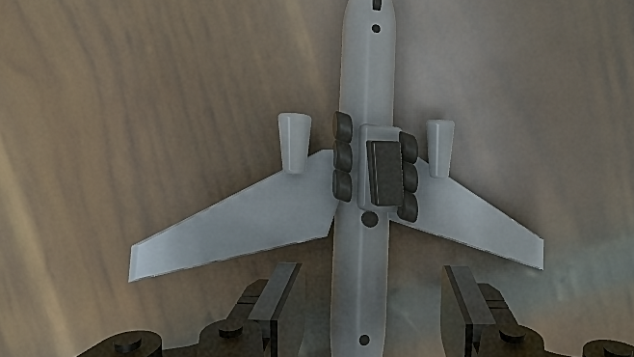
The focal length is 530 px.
Input: How far is it from the fingertips to the spot at pixel (256, 12)?
Output: 9.5 cm
Input: In gripper-forward terms, how far away is the spot at pixel (496, 274) from the tips?
Output: 3.1 cm
Input: Tell me whether the spot at pixel (496, 274) is left or right of the end effector.
Output: right
